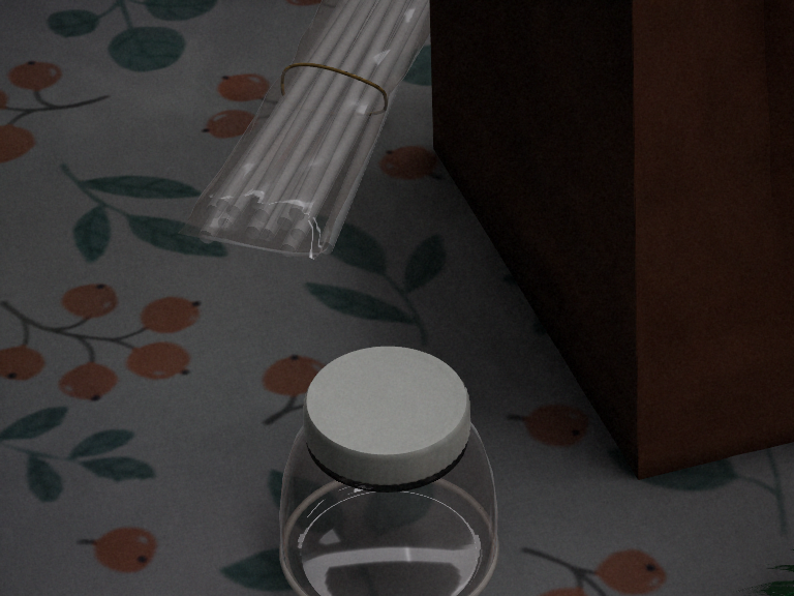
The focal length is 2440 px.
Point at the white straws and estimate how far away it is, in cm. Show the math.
Pixel: (326, 118)
Edges: (265, 94), (370, 157)
Size in the image = √((370 − 265)² + (157 − 94)²) = 122 px
True size ≈ 5.3 cm
Distance = focal length × true size ÷ size in the image = 2440 × 5.3 ÷ 122 = 106.0 cm
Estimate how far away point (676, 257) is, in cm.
80.3
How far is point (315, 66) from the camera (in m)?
1.023
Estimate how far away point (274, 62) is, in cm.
106.6
